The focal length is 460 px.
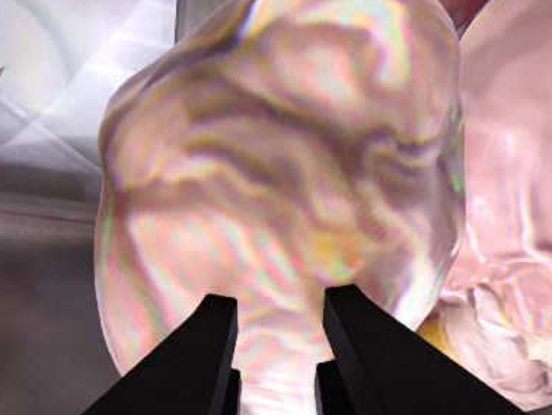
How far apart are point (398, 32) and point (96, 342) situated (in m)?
0.332

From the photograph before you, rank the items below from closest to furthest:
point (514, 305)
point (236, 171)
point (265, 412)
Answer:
1. point (236, 171)
2. point (265, 412)
3. point (514, 305)

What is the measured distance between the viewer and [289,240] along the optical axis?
8.5 centimetres

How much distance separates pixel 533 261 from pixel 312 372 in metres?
0.137

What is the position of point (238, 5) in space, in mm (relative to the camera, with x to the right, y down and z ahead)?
(-7, -40, 89)

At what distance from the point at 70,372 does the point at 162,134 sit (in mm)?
296

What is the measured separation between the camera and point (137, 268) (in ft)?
0.312

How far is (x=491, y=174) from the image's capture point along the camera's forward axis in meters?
0.177

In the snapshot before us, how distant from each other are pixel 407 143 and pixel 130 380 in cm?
6.1

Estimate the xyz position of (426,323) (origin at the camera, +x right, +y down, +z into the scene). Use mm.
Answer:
(91, 71, 291)

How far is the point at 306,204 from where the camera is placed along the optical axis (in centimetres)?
8.3

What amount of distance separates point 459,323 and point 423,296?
0.190 m

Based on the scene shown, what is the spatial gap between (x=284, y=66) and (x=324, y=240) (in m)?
0.032

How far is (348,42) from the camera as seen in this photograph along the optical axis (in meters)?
0.080

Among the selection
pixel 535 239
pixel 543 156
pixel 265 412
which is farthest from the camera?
pixel 535 239

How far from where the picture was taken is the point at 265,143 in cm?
8.2

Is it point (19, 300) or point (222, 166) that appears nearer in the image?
point (222, 166)

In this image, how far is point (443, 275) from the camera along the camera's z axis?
102 mm

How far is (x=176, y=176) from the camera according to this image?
0.085 meters

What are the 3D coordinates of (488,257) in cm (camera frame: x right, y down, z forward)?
(9.3, 2.1, 20.9)

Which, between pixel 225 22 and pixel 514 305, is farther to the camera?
pixel 514 305

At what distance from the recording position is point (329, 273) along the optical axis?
0.295 ft

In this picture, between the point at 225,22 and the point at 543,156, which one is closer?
the point at 225,22
